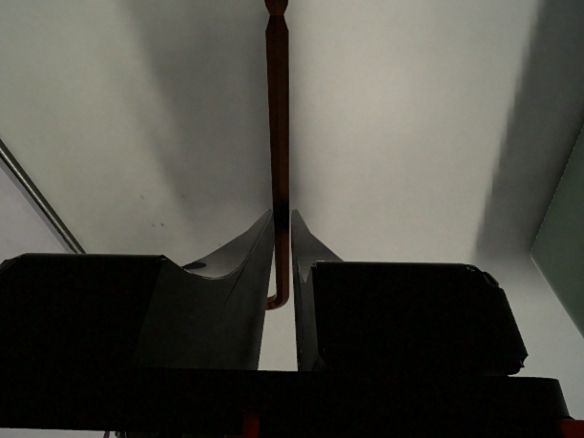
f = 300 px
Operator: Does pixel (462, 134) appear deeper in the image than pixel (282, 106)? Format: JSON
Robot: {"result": true}
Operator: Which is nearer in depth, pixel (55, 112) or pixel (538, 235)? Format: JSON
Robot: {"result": "pixel (55, 112)"}
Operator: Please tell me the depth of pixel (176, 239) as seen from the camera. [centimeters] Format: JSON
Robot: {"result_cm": 20.8}
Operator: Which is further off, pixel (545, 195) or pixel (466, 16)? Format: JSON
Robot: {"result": "pixel (545, 195)"}
